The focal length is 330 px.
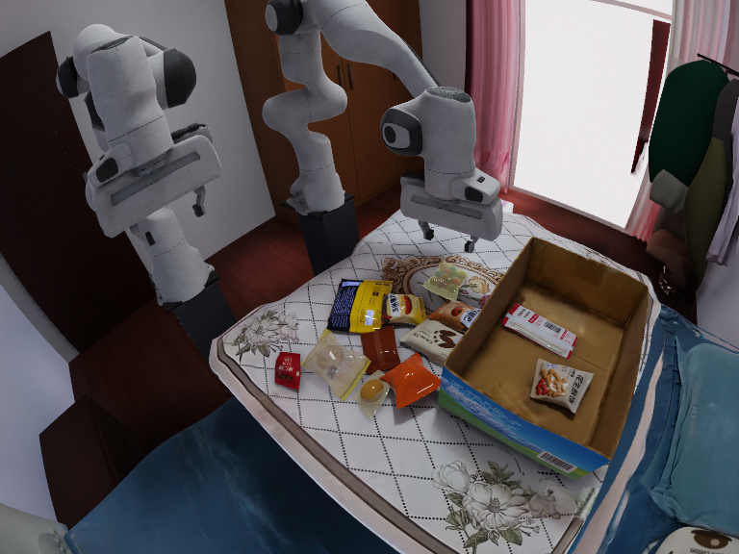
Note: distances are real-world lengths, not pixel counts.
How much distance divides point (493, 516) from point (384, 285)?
484 millimetres

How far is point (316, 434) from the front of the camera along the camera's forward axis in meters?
0.450

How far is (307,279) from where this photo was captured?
2079mm

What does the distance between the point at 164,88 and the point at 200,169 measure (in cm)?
14.7

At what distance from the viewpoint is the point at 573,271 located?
1.762ft

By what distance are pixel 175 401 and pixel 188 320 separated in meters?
1.052

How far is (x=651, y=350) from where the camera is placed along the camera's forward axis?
77.5 centimetres

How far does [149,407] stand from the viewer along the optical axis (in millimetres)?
1419

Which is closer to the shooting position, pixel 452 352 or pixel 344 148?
pixel 452 352

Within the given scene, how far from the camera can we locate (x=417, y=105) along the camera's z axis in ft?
1.539

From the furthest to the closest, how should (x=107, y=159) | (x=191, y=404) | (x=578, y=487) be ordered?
(x=191, y=404), (x=578, y=487), (x=107, y=159)

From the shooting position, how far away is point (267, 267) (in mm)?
2213

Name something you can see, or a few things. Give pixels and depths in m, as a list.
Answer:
- orange snack bag (407, 383): 0.456 m
- large yellow black packet (352, 298): 0.656 m
- blue cardboard box (575, 447): 0.291 m
- vacuum packed brown egg (375, 396): 0.476 m
- yellow edged snack bag (324, 359): 0.526 m
- red white flat snack packet (557, 341): 0.499 m

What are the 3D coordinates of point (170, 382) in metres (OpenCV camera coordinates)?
(-1.123, 0.596, 1.543)

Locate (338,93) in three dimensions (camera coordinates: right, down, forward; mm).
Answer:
(-90, -526, 832)

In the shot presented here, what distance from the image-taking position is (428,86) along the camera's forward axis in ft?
1.801

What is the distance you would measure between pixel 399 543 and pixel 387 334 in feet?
1.154

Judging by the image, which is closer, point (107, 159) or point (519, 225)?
point (107, 159)
